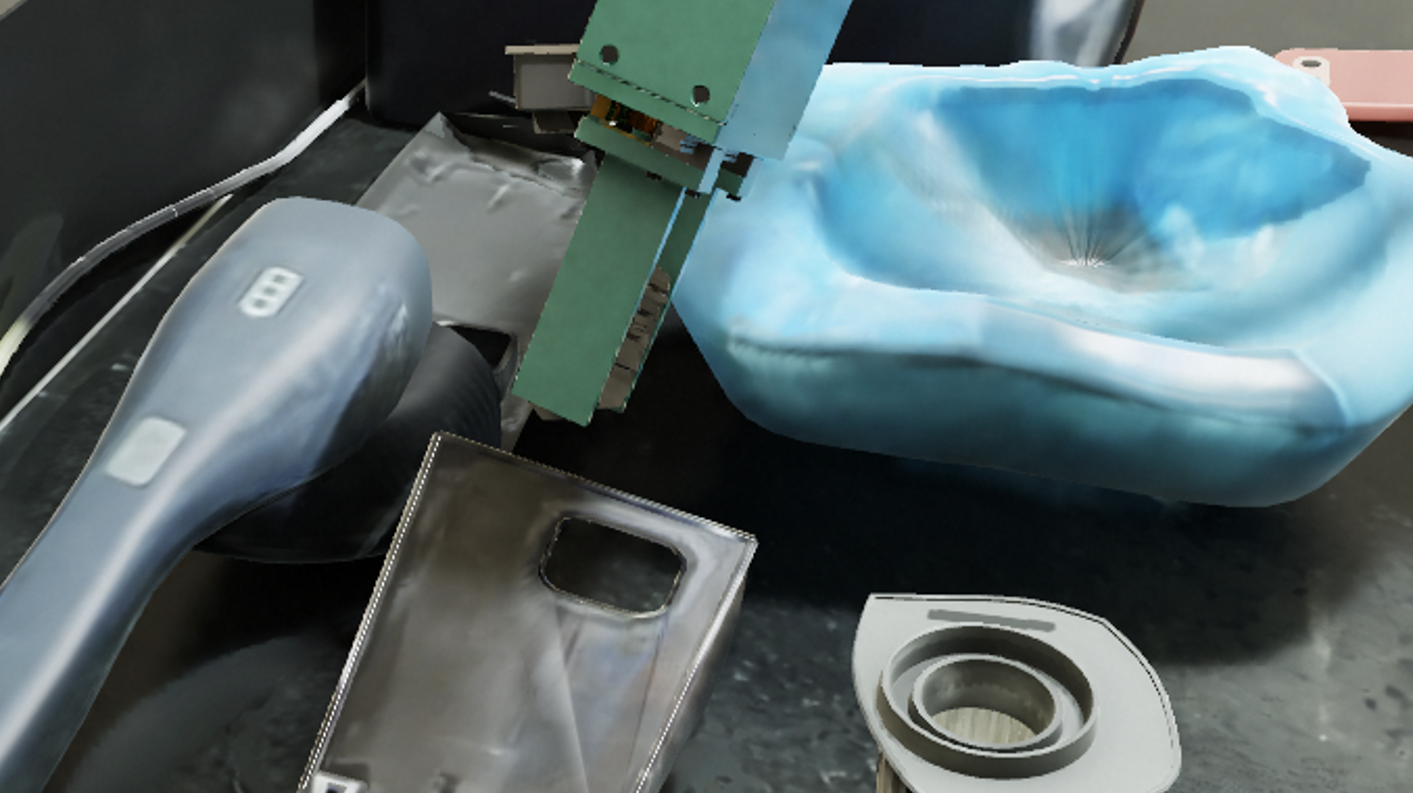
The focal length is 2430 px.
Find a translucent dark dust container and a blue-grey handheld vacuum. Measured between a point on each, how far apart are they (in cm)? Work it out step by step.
Translucent dark dust container: at (420, 754), depth: about 69.6 cm
Blue-grey handheld vacuum: at (460, 236), depth: about 98.0 cm
Offset across the image: about 20.1 cm
Depth offset = 98.0 - 69.6 = 28.4 cm
Total distance = sqrt(offset across the image^2 + depth offset^2) = sqrt(20.1^2 + 28.4^2) = 34.8 cm
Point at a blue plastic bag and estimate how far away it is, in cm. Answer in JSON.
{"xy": [1013, 316], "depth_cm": 80.3}
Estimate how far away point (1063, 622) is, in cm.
71.4
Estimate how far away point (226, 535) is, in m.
0.79
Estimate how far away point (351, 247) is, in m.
0.81
